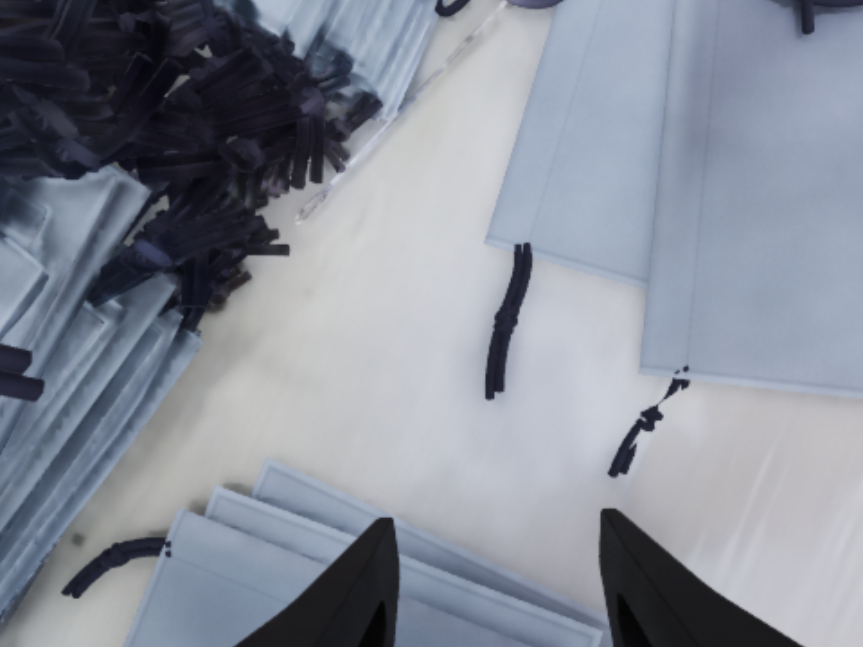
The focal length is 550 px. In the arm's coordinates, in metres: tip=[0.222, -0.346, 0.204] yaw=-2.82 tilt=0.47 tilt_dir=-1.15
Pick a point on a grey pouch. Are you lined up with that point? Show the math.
Grey pouch: pixel (779, 229)
Spot straight below the gripper: (510, 452)
Error right in the image ≈ 0.108 m
Error up in the image ≈ 0.082 m
Image right, in the arm's axes = (cos(yaw), sin(yaw)) = (cos(-2.82), sin(-2.82)) = (-0.949, -0.316)
Image up, in the arm's axes = (-sin(yaw), cos(yaw)) = (0.316, -0.949)
Move = error right × image right + error up × image up = 0.108 × (-0.949, -0.316) + 0.082 × (0.316, -0.949) = (-0.077, -0.112) m
Goal = tip + move = (0.222, -0.346) + (-0.077, -0.112) = (0.145, -0.458) m
Distance to move = √((-0.077)² + (-0.112)²) = 0.136 m
Lined up (within 0.02 m)? 0.136 ≥ 0.02, so no
